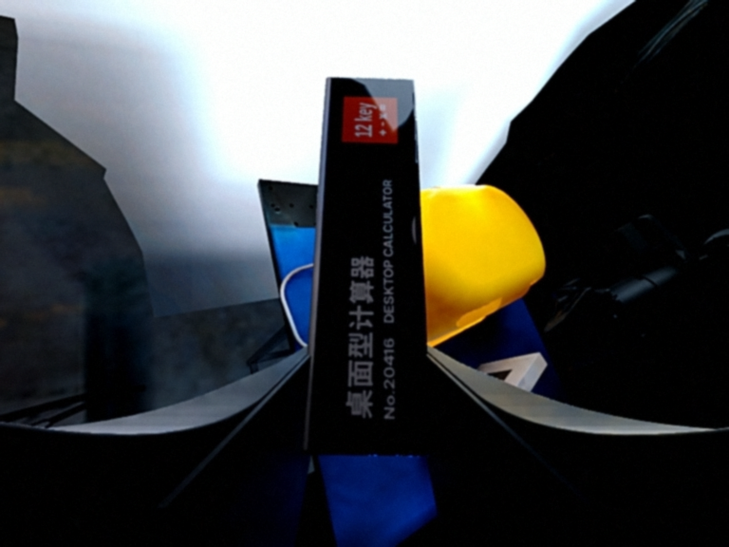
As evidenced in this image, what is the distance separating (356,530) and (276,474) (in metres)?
0.32

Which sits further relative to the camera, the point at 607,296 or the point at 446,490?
the point at 607,296

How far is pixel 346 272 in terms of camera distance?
0.318ft

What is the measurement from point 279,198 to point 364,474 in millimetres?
355

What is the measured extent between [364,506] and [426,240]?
28.6cm

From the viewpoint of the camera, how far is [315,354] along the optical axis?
0.09 meters

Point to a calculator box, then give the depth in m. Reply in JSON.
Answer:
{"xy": [351, 244], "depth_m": 0.100}

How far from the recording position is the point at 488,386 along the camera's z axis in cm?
6.0

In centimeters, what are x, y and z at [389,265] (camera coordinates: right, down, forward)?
(0.8, -0.3, 9.8)

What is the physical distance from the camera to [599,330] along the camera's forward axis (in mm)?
457

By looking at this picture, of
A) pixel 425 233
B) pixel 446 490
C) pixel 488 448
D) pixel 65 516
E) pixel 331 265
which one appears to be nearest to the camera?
pixel 65 516

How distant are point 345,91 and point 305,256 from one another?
29.3cm

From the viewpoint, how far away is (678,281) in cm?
39.1

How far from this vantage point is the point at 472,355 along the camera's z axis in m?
0.48

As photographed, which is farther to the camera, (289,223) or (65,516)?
(289,223)

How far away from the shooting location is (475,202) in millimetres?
396

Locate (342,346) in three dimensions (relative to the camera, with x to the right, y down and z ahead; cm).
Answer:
(-0.7, 2.2, 9.0)

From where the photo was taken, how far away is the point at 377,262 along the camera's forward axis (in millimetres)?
98
